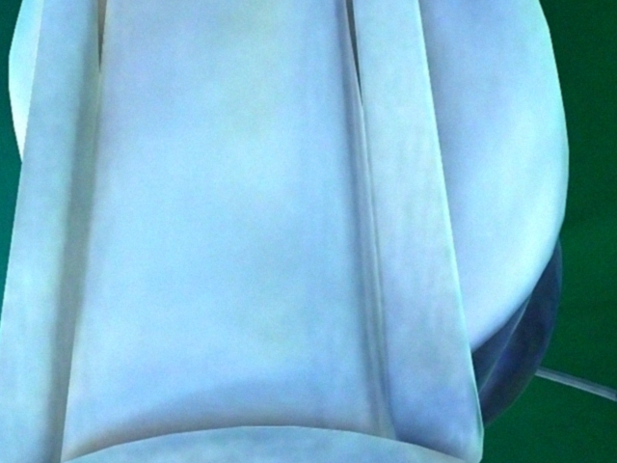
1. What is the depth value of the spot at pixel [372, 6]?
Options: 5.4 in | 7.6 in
5.4 in
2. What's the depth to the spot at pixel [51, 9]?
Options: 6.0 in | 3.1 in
6.0 in
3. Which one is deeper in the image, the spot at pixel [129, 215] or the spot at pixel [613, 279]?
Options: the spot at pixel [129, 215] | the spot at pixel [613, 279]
the spot at pixel [613, 279]
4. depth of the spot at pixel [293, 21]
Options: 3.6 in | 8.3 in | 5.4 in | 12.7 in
5.4 in
